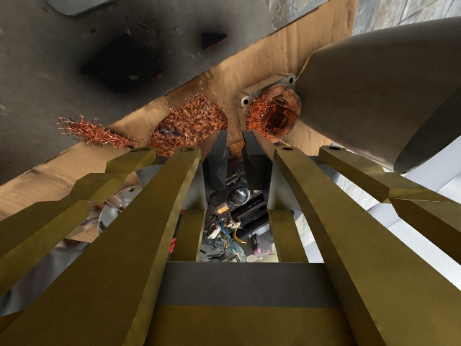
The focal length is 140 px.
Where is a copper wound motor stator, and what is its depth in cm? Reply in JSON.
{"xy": [276, 86], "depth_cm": 15.9}
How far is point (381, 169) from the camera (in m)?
0.040
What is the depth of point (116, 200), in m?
0.159
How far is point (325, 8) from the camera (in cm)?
17.5
